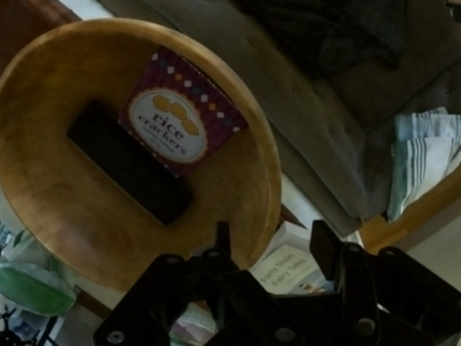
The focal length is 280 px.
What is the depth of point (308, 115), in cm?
62.8
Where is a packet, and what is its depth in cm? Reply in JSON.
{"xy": [167, 105], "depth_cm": 20.3}
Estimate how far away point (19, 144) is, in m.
0.244
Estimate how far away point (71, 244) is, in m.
0.303
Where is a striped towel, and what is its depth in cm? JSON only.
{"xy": [417, 146], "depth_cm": 60.3}
